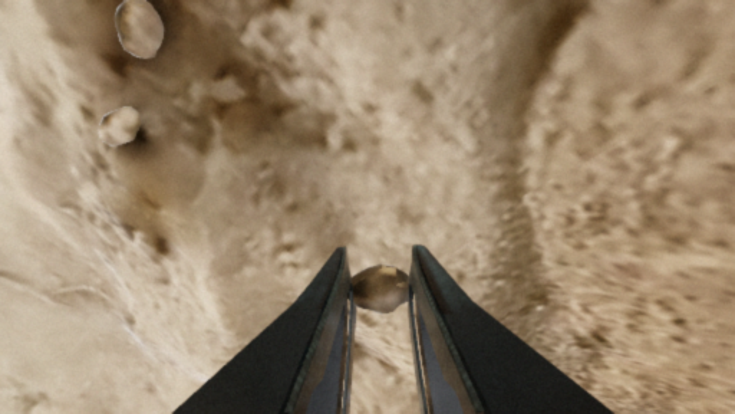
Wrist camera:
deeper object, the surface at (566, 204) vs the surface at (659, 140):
The surface at (566, 204)
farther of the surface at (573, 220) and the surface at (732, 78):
The surface at (573, 220)
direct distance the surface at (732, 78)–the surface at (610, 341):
6.4 inches
